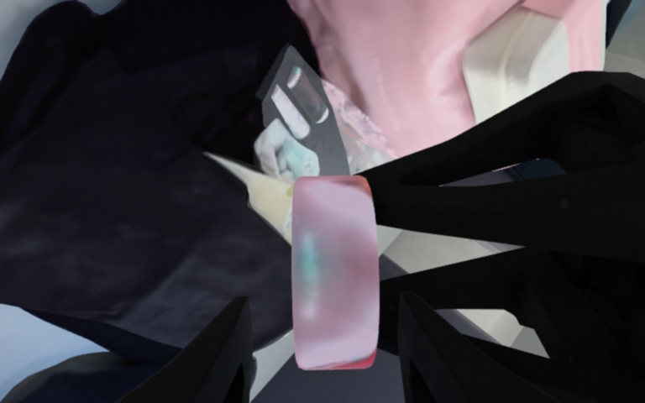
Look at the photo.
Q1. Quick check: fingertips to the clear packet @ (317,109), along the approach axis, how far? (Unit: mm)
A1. approx. 262 millimetres

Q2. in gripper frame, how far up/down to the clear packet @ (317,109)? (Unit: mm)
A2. 39 millimetres down

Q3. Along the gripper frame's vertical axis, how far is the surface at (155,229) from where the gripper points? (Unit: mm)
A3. 65 millimetres down

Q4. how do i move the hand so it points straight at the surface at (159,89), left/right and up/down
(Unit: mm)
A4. 85 millimetres left, 1 millimetre up

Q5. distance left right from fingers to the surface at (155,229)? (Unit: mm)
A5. 88 millimetres left

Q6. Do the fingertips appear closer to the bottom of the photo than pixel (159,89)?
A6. yes

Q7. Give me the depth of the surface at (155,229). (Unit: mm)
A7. approx. 266 millimetres

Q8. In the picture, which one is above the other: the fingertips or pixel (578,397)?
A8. the fingertips

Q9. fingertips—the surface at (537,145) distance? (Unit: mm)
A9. approx. 74 millimetres

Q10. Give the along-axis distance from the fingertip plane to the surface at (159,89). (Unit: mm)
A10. approx. 178 millimetres

